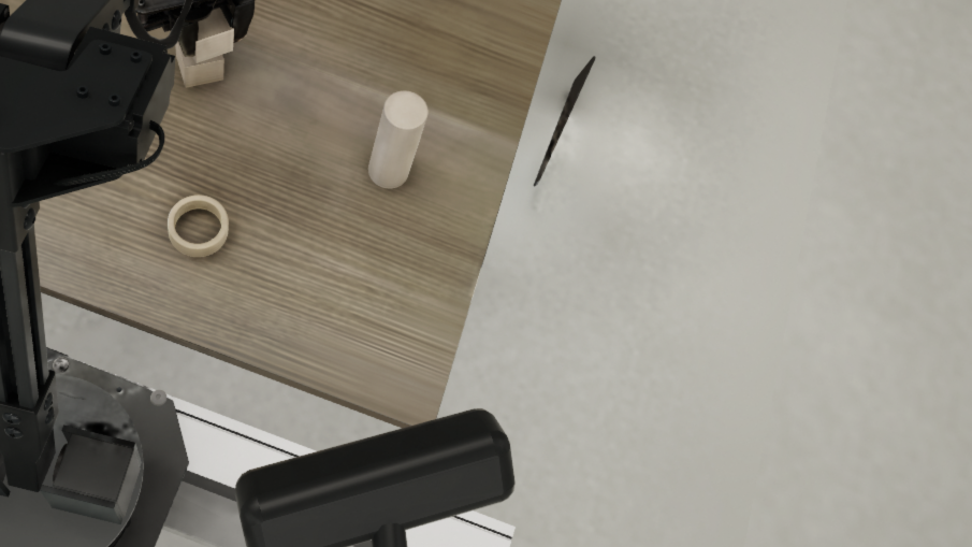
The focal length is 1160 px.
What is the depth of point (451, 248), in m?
0.82
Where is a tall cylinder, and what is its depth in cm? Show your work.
Pixel: (400, 125)
Endpoints: (377, 133), (417, 146)
Span in pixels = sqrt((417 - 377)^2 + (146 - 133)^2) = 42 px
Real span: about 2.9 cm
Distance from the camera = focal length * real span / span in pixels = 1160 * 2.9 / 42 = 80.1 cm
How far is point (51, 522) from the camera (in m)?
0.63
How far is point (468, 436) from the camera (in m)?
0.39
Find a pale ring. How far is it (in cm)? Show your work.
Pixel: (222, 235)
Endpoints: (198, 194), (198, 256)
Span in pixels = 256 - 194 = 62 px
Real span: about 4.2 cm
Distance from the camera = focal length * real span / span in pixels = 1160 * 4.2 / 62 = 78.6 cm
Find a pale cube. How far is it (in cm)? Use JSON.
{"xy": [206, 69], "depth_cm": 83.0}
